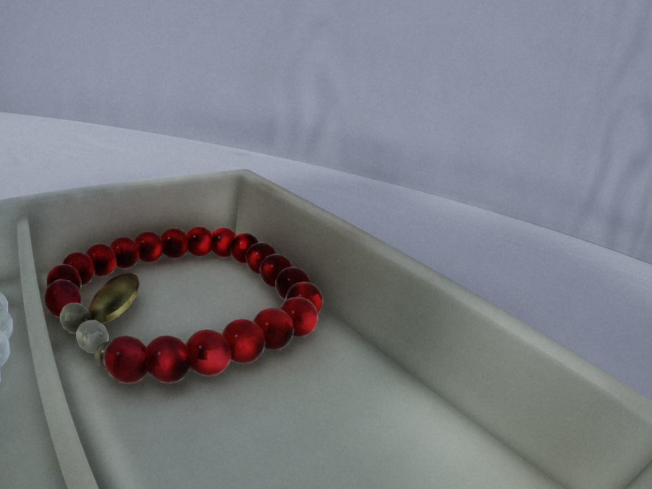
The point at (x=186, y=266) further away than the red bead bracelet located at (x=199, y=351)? yes
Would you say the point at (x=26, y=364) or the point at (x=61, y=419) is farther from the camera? point at (x=26, y=364)
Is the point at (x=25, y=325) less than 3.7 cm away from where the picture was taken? no
